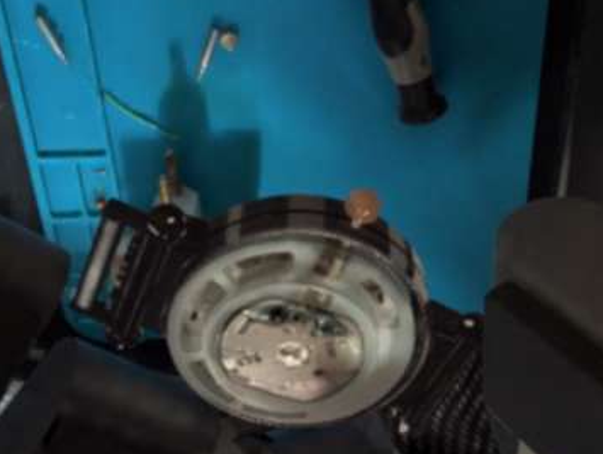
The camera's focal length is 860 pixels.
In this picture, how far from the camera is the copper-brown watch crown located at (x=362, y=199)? Roughly 3.9 in
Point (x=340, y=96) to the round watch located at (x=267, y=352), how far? Roughly 9.0 in
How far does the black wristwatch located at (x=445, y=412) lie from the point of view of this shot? Roughly 4.9 in
